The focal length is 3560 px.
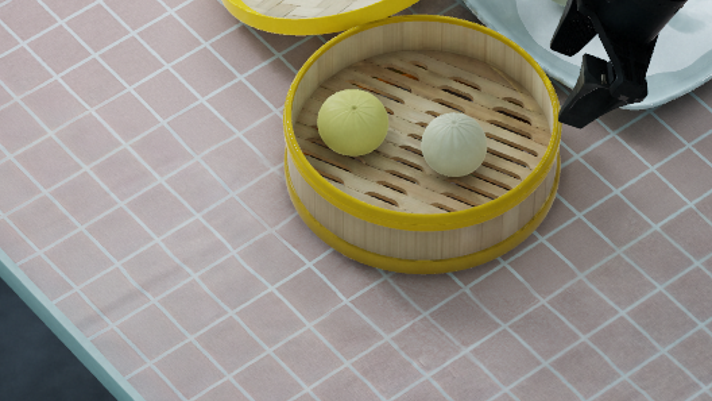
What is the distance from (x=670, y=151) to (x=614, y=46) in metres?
0.233

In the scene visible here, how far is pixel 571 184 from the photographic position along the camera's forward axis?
2.861 metres

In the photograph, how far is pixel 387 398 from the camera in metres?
2.723

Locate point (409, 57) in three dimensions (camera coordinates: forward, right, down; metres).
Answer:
(2.915, 0.044, -0.117)

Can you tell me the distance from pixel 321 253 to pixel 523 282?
162 millimetres

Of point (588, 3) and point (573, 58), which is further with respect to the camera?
point (573, 58)

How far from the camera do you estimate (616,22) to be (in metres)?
2.668

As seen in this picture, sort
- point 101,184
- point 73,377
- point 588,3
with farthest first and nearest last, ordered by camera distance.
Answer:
point 73,377, point 101,184, point 588,3

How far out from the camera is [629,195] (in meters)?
2.854

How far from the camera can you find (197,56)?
2.952m

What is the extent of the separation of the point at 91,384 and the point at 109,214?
0.854 m

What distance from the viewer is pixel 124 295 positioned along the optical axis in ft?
9.149

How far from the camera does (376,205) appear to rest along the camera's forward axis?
9.230ft

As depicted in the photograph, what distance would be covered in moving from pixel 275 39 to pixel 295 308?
286mm

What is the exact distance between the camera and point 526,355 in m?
2.749

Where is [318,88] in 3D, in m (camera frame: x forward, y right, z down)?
(2.894, -0.030, -0.091)

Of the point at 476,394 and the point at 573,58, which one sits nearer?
the point at 476,394
